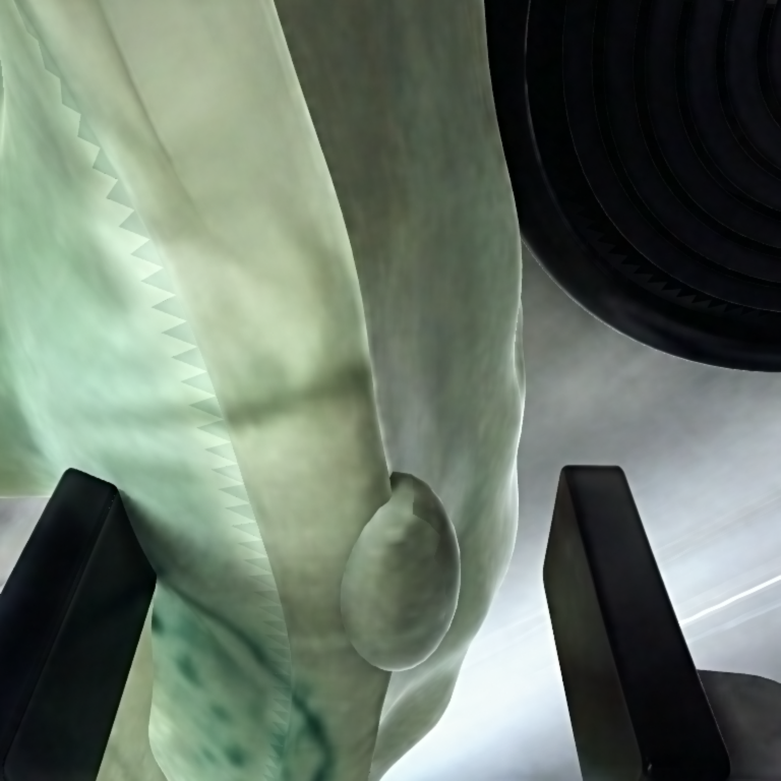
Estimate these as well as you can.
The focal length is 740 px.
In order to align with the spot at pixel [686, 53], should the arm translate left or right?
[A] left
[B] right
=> B
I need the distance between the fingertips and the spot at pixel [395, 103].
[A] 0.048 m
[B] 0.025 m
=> A
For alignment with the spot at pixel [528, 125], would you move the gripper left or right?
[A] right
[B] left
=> A
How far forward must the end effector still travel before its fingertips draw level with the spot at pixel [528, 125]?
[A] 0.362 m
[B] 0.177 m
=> B
